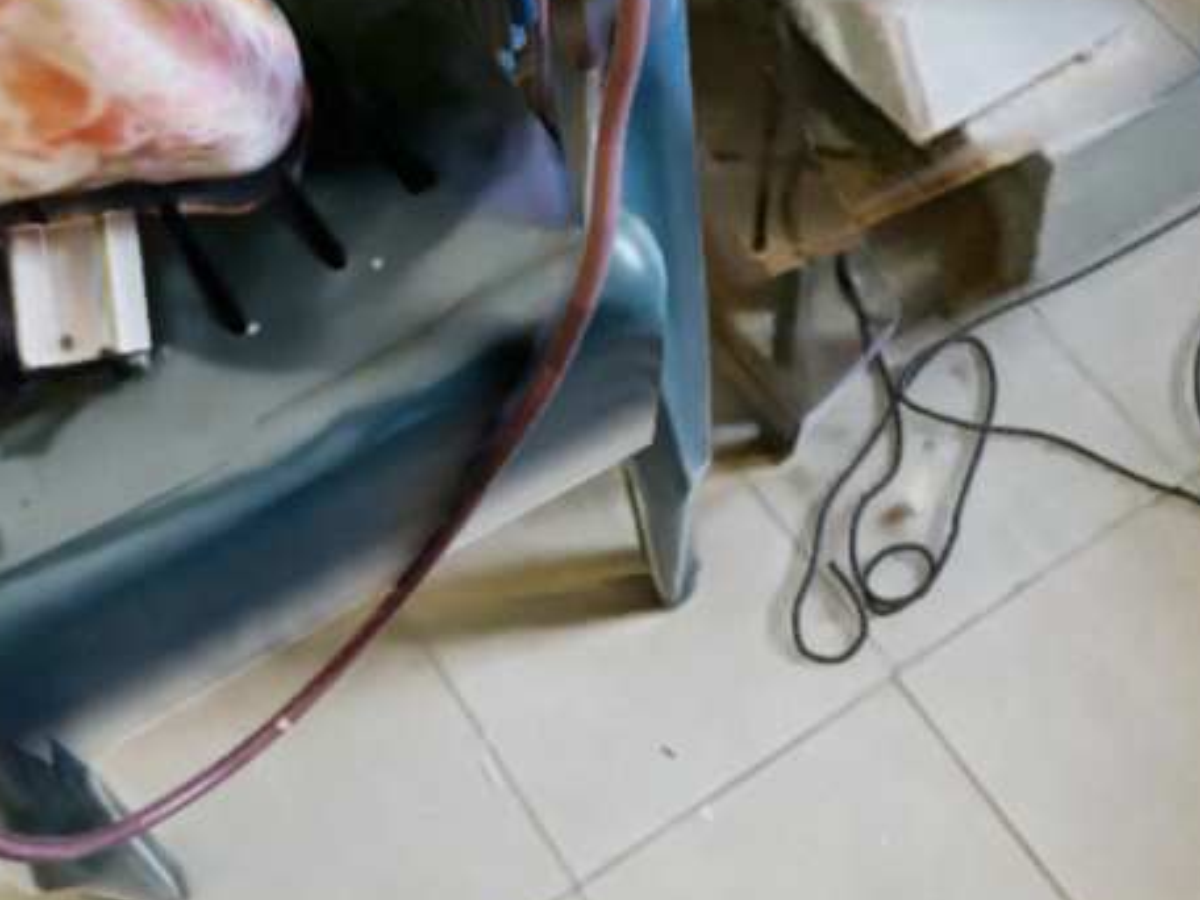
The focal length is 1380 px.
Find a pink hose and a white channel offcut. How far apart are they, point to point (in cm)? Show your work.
Pink hose: pixel (72, 848), depth: about 74.0 cm
White channel offcut: pixel (98, 275), depth: about 65.1 cm
Offset in the image plane: about 29.6 cm
Depth offset = 74.0 - 65.1 = 8.9 cm
Total distance = sqrt(offset in the image plane^2 + depth offset^2) = sqrt(29.6^2 + 8.9^2) = 30.9 cm
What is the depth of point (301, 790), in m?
1.166
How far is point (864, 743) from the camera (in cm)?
115.8
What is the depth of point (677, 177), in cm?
74.8
